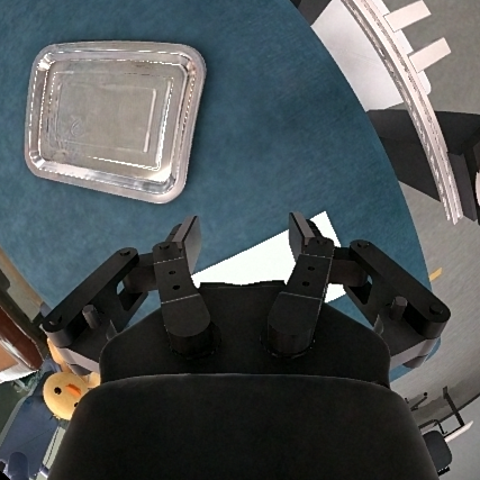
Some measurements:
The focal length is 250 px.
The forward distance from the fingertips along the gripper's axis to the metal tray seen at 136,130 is 15 centimeters.
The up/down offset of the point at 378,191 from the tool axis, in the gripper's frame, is 2 centimeters down.
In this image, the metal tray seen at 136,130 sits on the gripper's left.
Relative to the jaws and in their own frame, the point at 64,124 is 24 centimeters to the left, 8 centimeters up and 15 centimeters forward.
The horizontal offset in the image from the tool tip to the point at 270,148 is 3 centimeters to the right.
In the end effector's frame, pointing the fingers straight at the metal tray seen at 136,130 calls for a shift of 13 centimeters to the left and 6 centimeters up.
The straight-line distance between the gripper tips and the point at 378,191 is 23 centimeters.
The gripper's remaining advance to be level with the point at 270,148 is 15 centimeters.
